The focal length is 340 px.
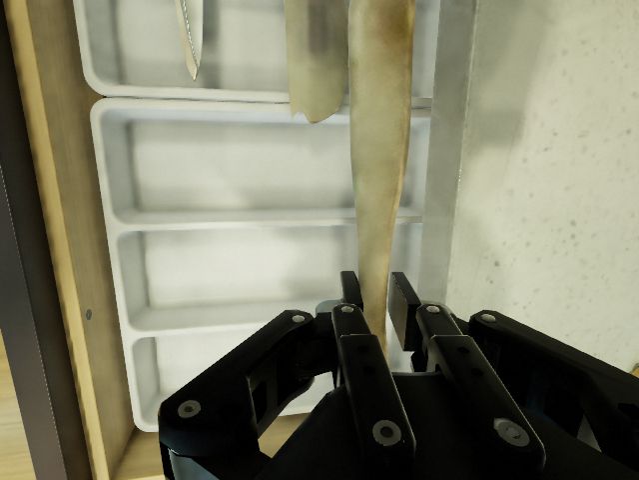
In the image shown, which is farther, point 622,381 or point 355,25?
point 355,25

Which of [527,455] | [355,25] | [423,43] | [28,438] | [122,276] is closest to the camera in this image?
[527,455]

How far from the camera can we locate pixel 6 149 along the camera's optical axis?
186 mm

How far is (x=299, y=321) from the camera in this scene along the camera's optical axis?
0.117m

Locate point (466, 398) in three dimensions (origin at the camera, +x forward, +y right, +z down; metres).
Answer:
(0.081, 0.035, 0.038)

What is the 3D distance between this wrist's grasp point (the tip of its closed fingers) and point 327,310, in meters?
0.043

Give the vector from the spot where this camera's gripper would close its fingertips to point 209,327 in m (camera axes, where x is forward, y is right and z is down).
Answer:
(0.123, -0.122, 0.052)

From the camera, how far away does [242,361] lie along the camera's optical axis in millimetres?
98

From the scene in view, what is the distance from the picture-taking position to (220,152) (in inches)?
11.96

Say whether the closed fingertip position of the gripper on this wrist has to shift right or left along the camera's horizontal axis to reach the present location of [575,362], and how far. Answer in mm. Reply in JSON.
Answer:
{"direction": "right", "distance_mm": 48}

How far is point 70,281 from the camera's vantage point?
0.227 meters

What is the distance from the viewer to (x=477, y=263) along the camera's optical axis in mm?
197

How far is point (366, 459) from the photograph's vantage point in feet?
0.221

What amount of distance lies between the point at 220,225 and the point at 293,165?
91mm

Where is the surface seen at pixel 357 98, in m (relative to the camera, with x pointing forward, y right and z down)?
(0.137, 0.015, -0.057)

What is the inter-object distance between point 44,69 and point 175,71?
99 mm

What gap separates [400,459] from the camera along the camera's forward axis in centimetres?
6.5

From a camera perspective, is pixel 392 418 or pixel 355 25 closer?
pixel 392 418

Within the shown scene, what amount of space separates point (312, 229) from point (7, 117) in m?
0.229

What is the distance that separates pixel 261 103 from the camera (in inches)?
10.27

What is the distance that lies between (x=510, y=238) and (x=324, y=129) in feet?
0.617

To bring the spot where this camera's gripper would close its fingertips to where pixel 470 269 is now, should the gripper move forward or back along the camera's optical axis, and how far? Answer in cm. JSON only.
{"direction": "forward", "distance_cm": 2.5}

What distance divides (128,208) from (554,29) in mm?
312

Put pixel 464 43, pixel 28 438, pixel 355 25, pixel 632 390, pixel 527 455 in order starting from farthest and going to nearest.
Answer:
pixel 28 438 > pixel 464 43 > pixel 355 25 > pixel 632 390 > pixel 527 455

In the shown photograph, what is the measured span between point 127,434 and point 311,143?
12.24 inches

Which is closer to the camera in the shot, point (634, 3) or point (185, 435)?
point (185, 435)

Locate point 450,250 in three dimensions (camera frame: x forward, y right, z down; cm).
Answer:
(19.3, 7.5, 0.6)
